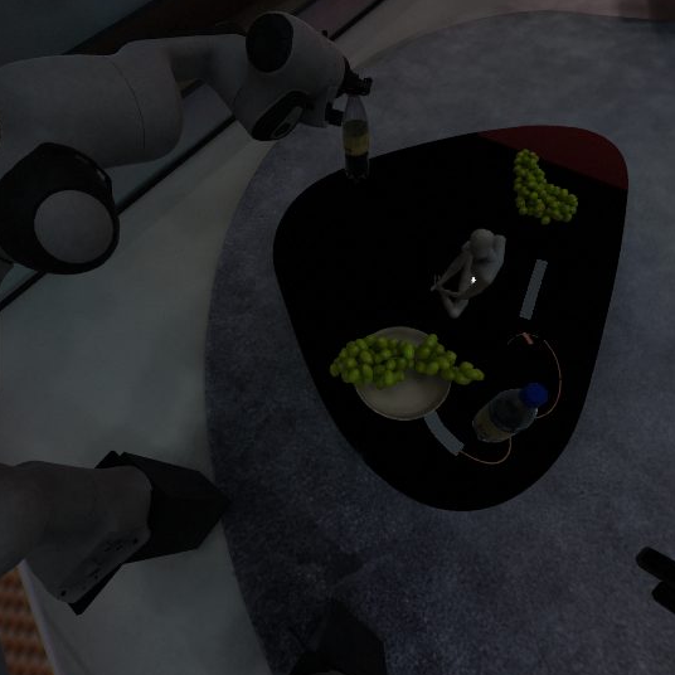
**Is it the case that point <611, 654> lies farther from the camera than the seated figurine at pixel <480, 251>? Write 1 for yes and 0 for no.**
1

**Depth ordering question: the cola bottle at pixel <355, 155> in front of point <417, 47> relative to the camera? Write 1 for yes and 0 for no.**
1

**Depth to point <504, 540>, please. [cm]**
It's roughly 95.7cm from the lens.

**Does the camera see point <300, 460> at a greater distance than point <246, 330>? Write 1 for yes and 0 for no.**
0

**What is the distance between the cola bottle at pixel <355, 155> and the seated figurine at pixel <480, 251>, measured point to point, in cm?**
It's about 42.1cm.

